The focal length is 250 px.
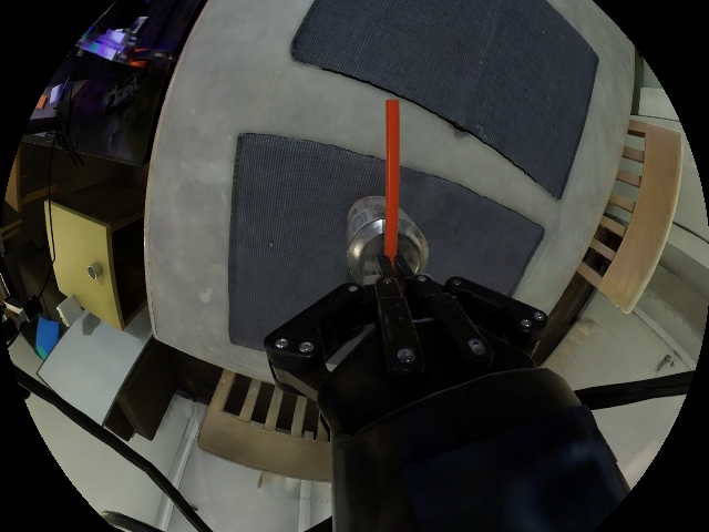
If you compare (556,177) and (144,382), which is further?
(144,382)

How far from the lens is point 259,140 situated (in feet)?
0.798

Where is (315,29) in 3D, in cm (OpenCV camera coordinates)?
(-4.5, -27.0, 18.5)

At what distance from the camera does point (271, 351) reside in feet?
0.271

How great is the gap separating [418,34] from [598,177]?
39.4 cm

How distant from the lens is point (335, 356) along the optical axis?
1.275 ft

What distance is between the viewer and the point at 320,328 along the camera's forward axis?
99 mm

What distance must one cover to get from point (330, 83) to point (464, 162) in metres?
0.186

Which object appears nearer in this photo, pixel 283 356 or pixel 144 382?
pixel 283 356

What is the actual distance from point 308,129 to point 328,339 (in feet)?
0.773

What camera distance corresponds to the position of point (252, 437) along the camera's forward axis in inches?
16.09

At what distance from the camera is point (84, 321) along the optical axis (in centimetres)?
79.9

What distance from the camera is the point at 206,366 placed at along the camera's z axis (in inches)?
57.16

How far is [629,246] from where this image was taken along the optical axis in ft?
0.903

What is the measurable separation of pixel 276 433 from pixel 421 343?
0.531 metres

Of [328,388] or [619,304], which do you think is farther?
[619,304]

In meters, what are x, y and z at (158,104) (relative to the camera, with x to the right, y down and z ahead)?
(-0.287, -0.237, 0.223)
